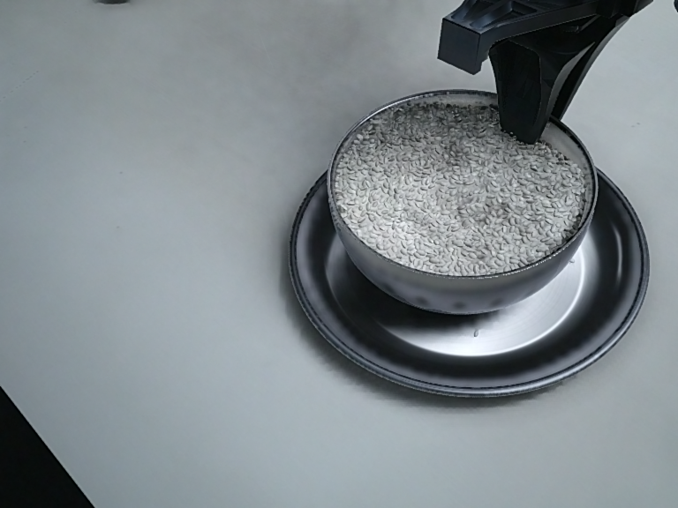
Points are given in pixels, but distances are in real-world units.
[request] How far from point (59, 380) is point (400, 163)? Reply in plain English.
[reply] I'd say 21.8cm.
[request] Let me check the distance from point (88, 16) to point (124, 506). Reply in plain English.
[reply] 43.7cm
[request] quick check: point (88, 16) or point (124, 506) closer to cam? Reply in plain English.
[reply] Point (124, 506).
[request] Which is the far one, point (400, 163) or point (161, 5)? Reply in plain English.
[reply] I think point (161, 5).
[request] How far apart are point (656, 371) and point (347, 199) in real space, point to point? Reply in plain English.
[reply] Close to 17.9cm.
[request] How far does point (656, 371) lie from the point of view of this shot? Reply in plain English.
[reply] 37.0cm from the camera.
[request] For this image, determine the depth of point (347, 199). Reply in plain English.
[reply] It's about 37.6cm away.
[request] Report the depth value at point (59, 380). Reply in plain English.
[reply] It's roughly 39.3cm from the lens.
